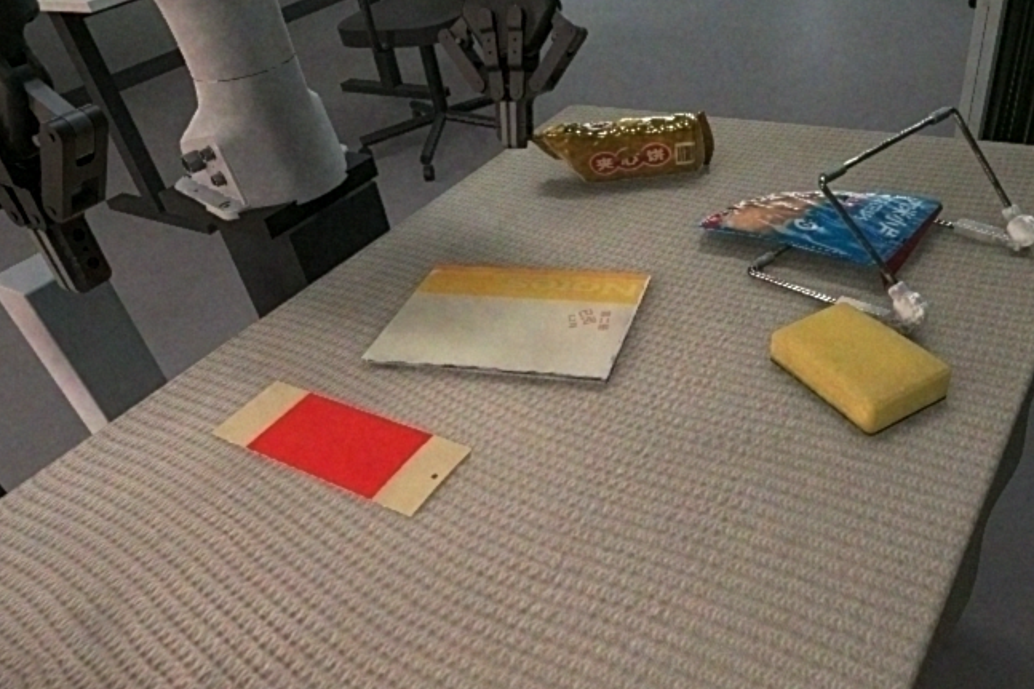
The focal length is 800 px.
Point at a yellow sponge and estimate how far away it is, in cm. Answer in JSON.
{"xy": [900, 381], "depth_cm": 52.4}
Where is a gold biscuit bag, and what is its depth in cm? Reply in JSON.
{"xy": [592, 154], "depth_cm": 84.0}
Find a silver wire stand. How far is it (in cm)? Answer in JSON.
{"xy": [1015, 232], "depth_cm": 65.9}
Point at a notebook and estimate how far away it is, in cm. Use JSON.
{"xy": [555, 338], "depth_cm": 64.5}
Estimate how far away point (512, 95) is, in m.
0.649
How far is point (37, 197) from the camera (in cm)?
38.1
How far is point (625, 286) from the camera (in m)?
0.696
